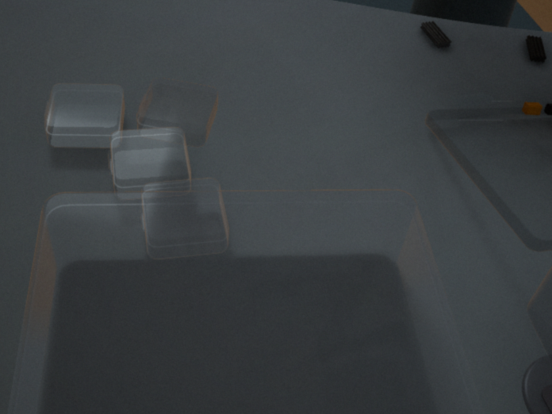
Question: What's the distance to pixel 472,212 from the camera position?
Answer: 50.2 cm.

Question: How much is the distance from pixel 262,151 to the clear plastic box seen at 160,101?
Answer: 8.5 cm.

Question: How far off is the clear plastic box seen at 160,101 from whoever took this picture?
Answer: 52.3 cm.

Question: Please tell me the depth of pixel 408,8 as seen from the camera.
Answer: 143.1 cm.

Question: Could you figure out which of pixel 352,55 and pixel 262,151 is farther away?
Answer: Pixel 352,55.

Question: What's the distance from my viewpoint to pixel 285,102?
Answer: 56.9 cm.

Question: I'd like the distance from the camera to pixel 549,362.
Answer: 41.7 cm.

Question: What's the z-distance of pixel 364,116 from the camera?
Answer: 56.6 cm.

